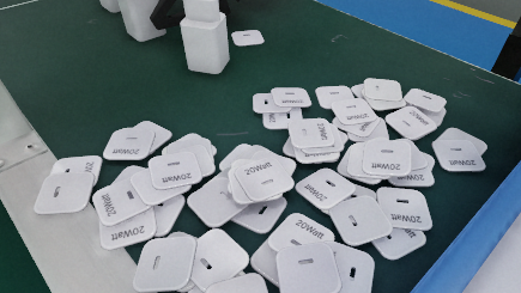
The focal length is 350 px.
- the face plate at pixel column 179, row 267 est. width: 3.1 centimetres
